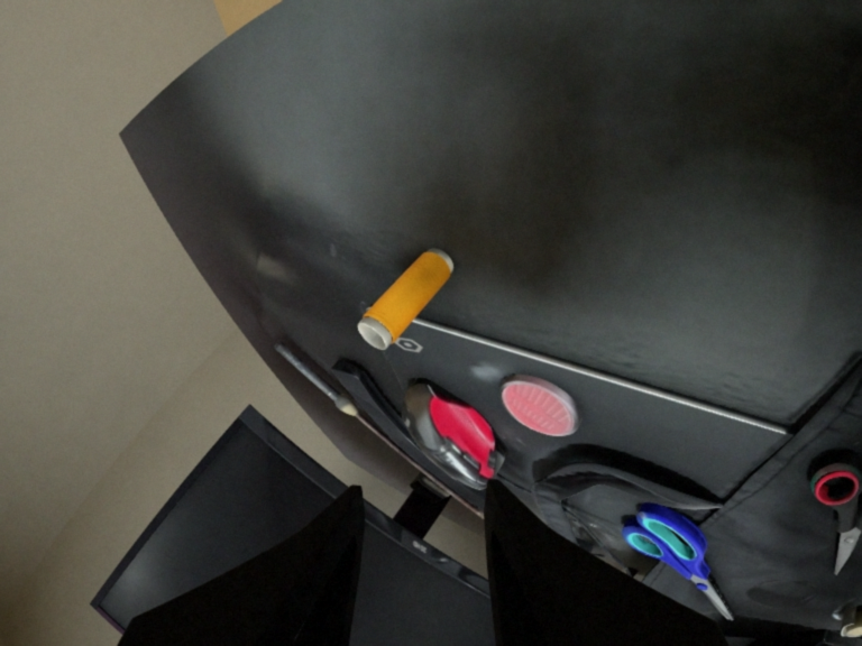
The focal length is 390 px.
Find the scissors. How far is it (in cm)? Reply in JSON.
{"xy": [845, 467], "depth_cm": 9.9}
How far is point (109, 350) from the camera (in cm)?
108.5
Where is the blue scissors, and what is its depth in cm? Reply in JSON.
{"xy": [651, 516], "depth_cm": 23.3}
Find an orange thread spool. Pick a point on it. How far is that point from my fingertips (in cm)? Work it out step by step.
Where the fingertips would meet: at (423, 499), depth ≈ 10.5 cm
Orange thread spool: at (434, 270), depth ≈ 18.8 cm
Ahead = object depth - fingertip depth = 18.8 - 10.5 = 8.3 cm
Right of the fingertips ≈ 0.4 cm
Down from the fingertips ≈ -7.6 cm
Straight-line distance = √(ahead² + right² + down²) = √(8.3² + 0.4² + (-7.6)²) = 11.3 cm
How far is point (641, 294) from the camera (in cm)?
14.3
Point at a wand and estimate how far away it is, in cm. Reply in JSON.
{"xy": [341, 402], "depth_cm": 45.2}
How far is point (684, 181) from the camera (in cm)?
10.2
